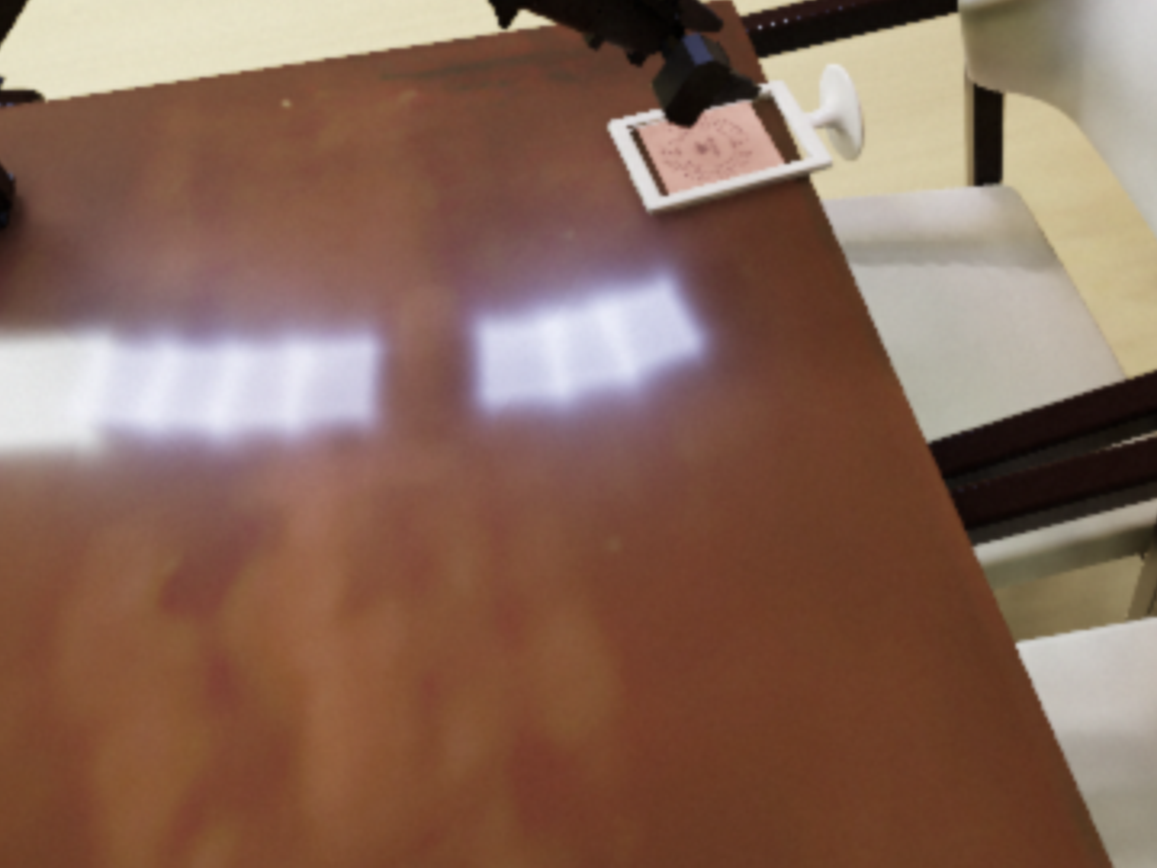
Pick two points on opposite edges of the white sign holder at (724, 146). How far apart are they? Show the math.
Actual span ≈ 21.3 cm
Opposite edges: (627, 169), (860, 110)
Apparent span = √((860 − 627)² + (169 − 110)²) = 240 px
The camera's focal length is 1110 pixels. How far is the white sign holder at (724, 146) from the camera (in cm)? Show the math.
Distance from the camera = focal length × actual span ÷ apparent span = 1110 × 21.3 ÷ 240 = 98.5 cm
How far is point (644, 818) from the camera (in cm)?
65.2
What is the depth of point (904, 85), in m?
2.23
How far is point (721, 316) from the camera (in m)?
0.88
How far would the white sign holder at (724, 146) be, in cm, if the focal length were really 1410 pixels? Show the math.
Distance from the camera = focal length × actual span ÷ apparent span = 1410 × 21.3 ÷ 240 = 125.1 cm
